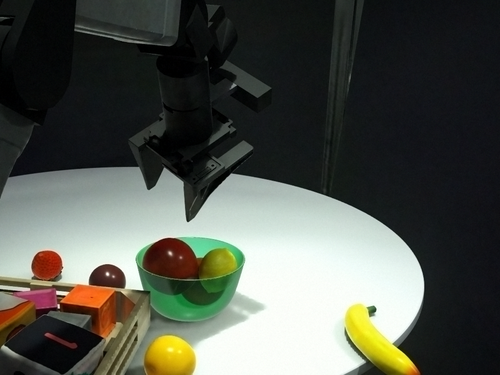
gripper opening for the red toy strawberry located at 45,265:
4.6 centimetres.
which farther the yellow toy banana located at 389,364 or the red toy strawberry located at 45,265:
The red toy strawberry.
